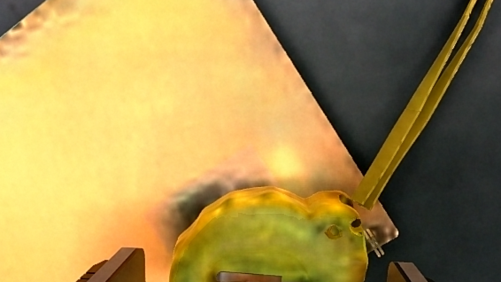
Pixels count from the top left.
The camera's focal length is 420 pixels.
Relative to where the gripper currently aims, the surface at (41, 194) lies 91 millimetres left and 24 millimetres up.
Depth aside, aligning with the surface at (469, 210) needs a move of 83 millimetres right and 17 millimetres up.
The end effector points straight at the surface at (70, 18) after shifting 71 millimetres left and 90 millimetres up.
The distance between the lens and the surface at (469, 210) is 172 millimetres.
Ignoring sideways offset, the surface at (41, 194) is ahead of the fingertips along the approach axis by 17 millimetres.
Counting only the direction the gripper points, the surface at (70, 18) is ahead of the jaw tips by 17 millimetres.
